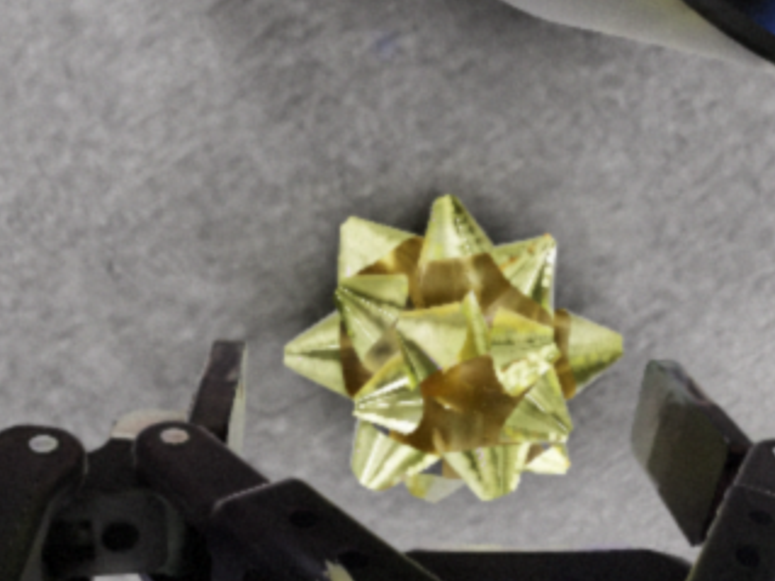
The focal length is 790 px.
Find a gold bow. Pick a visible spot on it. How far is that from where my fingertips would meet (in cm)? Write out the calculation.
Where the fingertips would meet: at (445, 372), depth ~ 16.7 cm
Gold bow: at (460, 387), depth ~ 16.7 cm
Ahead = object depth - fingertip depth = 16.7 - 16.7 = 0.0 cm
Right of the fingertips ~ 0.3 cm
Down from the fingertips ~ 0.4 cm
Straight-line distance = sqrt(ahead**2 + right**2 + down**2) = sqrt(0.0**2 + 0.3**2 + 0.4**2) = 0.5 cm
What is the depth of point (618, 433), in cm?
18.2
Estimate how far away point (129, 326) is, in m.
0.179
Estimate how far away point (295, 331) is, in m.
0.177
